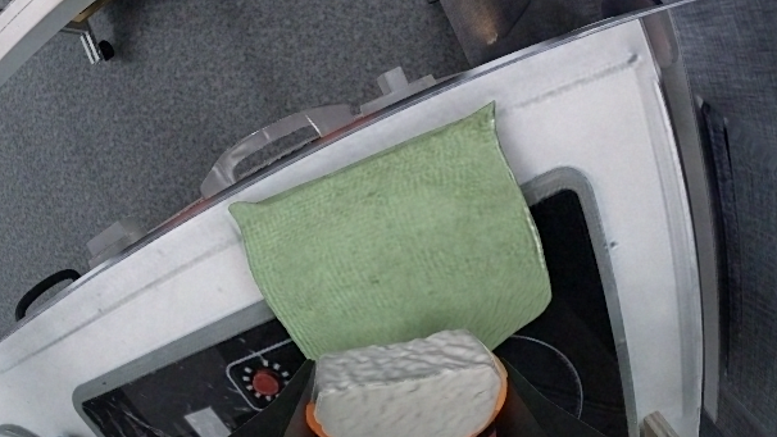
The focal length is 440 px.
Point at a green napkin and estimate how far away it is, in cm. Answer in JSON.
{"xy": [385, 276], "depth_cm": 16.1}
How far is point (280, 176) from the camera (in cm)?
16.2
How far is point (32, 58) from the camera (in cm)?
67.7
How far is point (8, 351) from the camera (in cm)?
18.7
